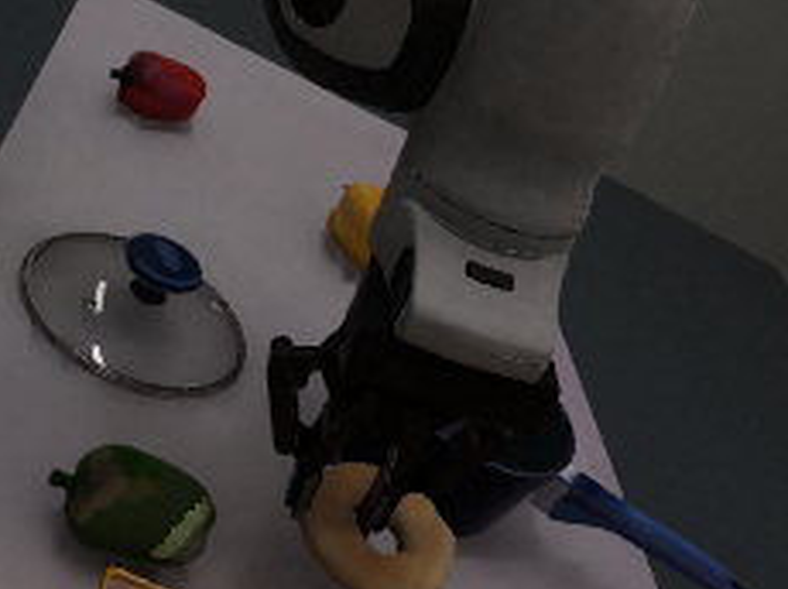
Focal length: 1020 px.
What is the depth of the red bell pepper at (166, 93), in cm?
92.0
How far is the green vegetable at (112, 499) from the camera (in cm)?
54.0
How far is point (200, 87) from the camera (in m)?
0.971
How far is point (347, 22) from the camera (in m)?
0.415
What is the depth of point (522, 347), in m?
0.404
